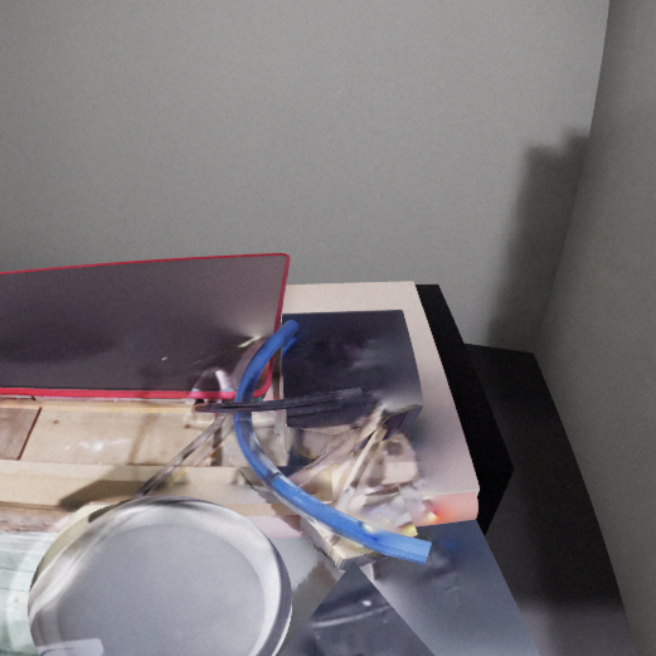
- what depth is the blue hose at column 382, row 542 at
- 0.301 m
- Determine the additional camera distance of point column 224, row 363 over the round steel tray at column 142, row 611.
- 0.236 m
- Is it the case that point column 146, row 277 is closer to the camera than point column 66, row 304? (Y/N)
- N
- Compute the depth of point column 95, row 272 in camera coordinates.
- 0.708 m
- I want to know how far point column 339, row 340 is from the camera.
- 0.554 m
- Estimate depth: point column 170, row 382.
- 0.469 m
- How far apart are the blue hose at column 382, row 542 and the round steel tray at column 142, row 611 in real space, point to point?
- 0.153 m
